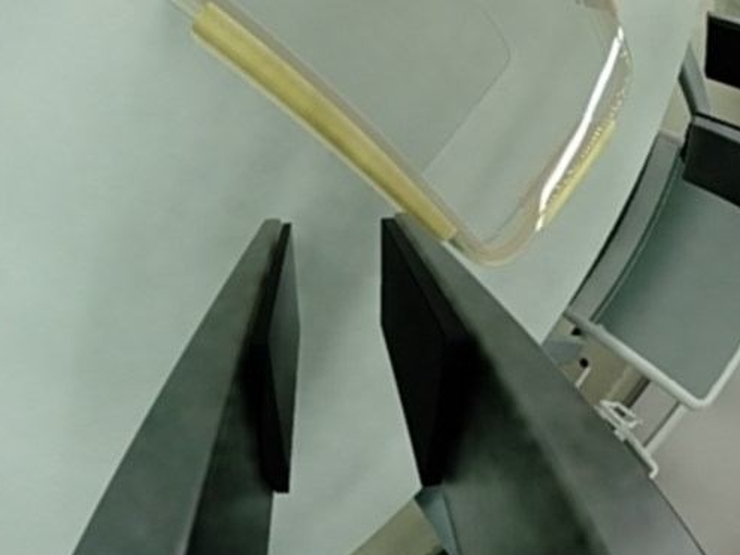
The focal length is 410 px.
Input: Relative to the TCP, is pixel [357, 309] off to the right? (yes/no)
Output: yes
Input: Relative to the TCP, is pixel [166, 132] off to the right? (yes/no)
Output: no
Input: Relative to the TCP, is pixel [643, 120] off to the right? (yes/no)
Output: yes
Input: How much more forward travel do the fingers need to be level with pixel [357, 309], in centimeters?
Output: 13.4 centimeters
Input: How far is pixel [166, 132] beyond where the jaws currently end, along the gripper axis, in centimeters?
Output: 8.5 centimeters
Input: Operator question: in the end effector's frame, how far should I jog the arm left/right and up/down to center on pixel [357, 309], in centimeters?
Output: right 2.0 centimeters and down 8.1 centimeters
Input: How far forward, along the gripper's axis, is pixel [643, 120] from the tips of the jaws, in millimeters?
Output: 215 millimeters
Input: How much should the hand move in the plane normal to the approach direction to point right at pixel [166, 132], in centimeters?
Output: left 7.2 centimeters and up 3.2 centimeters
